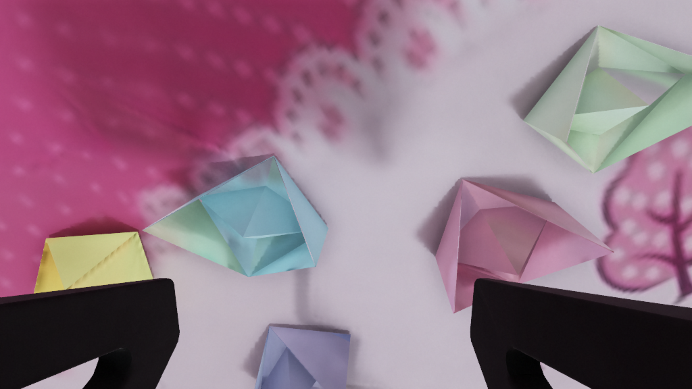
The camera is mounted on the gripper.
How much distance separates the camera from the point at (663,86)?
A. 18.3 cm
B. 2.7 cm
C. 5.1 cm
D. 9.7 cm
D.
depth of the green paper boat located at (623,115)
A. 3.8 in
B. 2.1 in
A.
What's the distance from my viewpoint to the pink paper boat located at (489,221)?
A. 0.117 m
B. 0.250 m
A.
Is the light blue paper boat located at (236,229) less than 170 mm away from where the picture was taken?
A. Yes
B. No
A.
